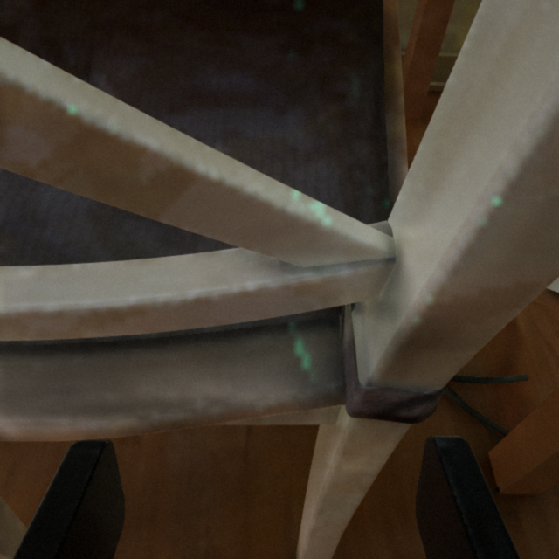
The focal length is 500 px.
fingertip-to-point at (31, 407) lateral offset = 4.2 inches to the left
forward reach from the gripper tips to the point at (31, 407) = 3.9 inches
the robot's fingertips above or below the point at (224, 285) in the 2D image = below
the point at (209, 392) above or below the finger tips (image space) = above
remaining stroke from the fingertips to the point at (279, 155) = 8.9 inches
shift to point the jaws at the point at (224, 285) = 0.6 inches to the left / 0.2 inches up
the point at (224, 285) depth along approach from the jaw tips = 2.7 inches
